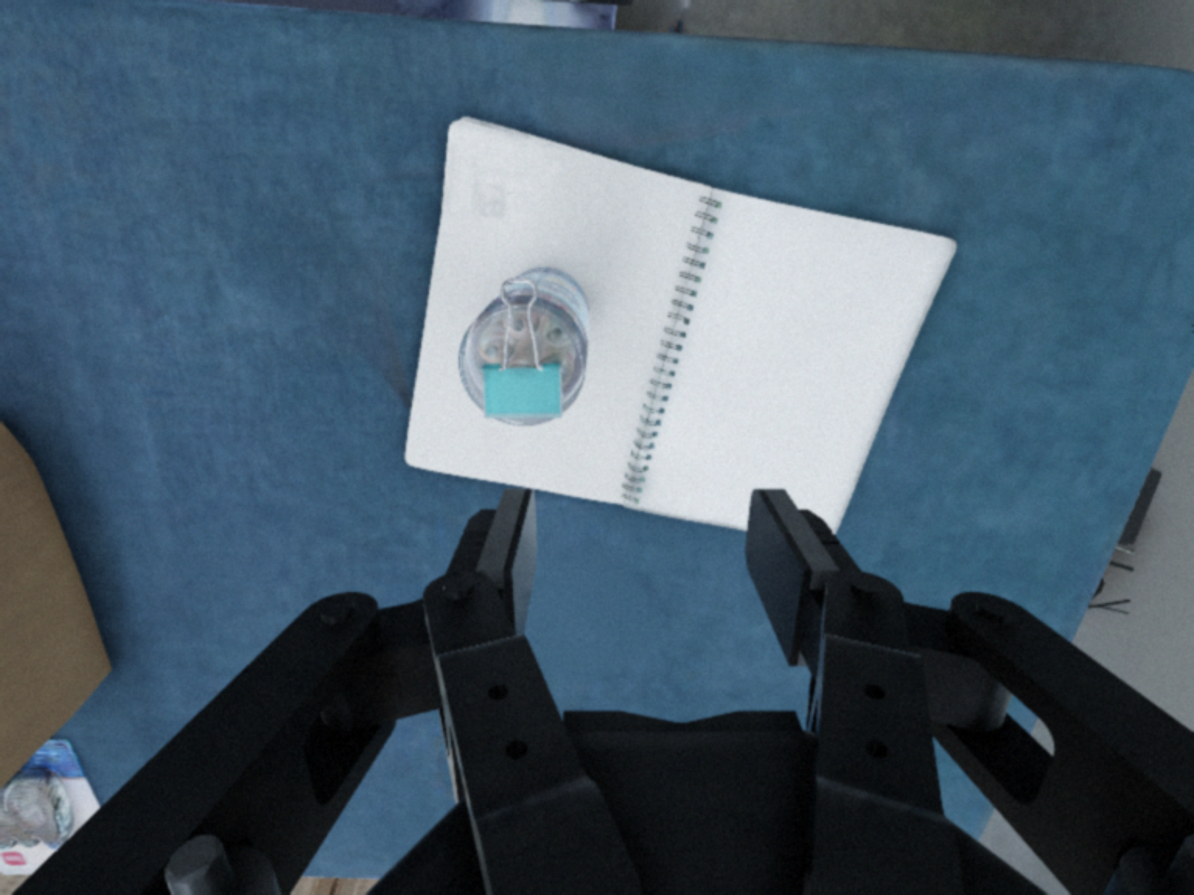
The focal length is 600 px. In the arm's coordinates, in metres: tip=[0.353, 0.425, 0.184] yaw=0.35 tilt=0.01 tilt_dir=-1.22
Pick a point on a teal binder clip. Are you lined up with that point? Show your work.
Teal binder clip: pixel (540, 392)
Spot straight below the gripper: (615, 326)
Error right in the image: about -0.033 m
Error up in the image: about 0.003 m
Image right, in the arm's axes = (cos(yaw), sin(yaw)) = (cos(0.35), sin(0.35)) = (0.939, 0.343)
Image up, in the arm's axes = (-sin(yaw), cos(yaw)) = (-0.343, 0.939)
Move = error right * image right + error up * image up = -0.033 * (0.939, 0.343) + 0.003 * (-0.343, 0.939) = (-0.032, -0.009) m
Goal = tip + move = (0.353, 0.425) + (-0.032, -0.009) = (0.321, 0.416) m
Length of the move = sqrt((-0.032)^2 + (-0.009)^2) = 0.033 m
Lined up (within 0.02 m)? 0.033 >= 0.02, so no
